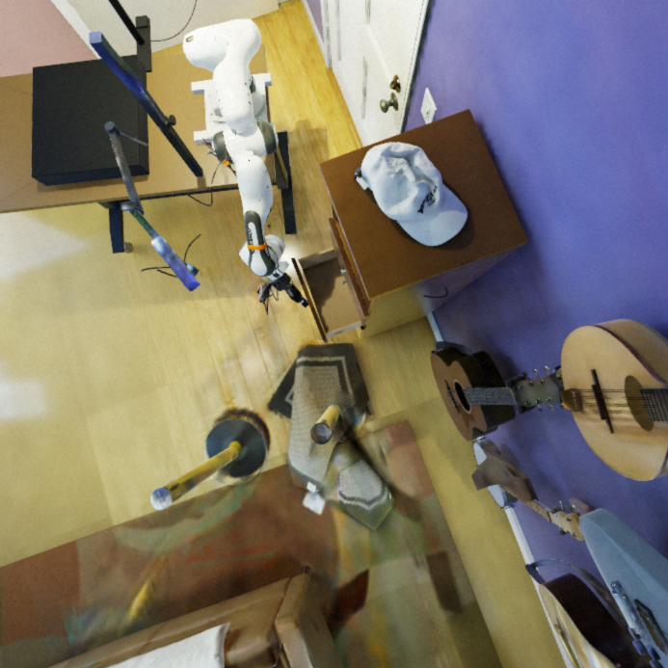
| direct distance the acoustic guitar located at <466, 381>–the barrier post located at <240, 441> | 1404 millimetres |
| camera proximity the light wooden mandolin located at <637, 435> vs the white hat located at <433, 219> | The light wooden mandolin |
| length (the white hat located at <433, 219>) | 279 millimetres |
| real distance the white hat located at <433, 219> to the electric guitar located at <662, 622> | 867 millimetres |
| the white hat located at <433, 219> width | 152 millimetres |
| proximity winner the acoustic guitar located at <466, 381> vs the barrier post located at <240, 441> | The acoustic guitar |
